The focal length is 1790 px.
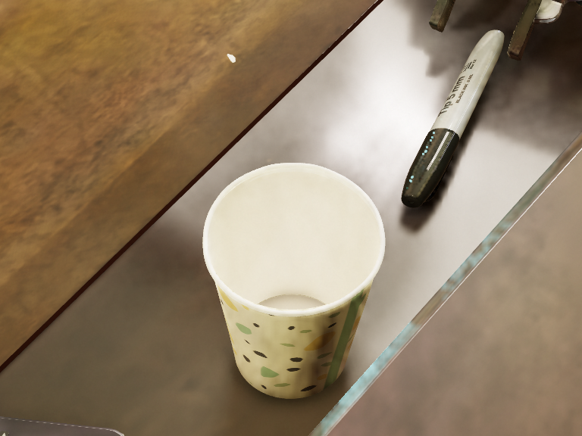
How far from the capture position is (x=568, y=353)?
2.161 feet

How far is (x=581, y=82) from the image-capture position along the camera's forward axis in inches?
41.77

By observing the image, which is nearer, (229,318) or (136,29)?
(229,318)

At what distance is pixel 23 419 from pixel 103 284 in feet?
0.426

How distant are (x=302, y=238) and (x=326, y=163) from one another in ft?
0.354

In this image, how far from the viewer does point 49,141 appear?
3.439 ft

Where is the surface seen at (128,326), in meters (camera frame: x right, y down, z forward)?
(-0.087, 0.058, 0.961)

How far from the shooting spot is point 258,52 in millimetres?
1078

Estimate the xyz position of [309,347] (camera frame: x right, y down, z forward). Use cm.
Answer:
(0.9, 6.4, 87.9)

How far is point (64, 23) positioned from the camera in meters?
1.112

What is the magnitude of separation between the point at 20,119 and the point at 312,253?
0.228 m

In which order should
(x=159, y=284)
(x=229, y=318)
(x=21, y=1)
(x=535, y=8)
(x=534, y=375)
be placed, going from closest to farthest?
(x=534, y=375) < (x=229, y=318) < (x=159, y=284) < (x=535, y=8) < (x=21, y=1)

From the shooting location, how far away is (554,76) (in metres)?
1.063

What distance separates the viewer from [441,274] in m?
0.982

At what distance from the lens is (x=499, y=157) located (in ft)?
3.373

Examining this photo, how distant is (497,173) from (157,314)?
213 millimetres

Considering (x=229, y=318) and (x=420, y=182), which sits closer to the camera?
(x=229, y=318)
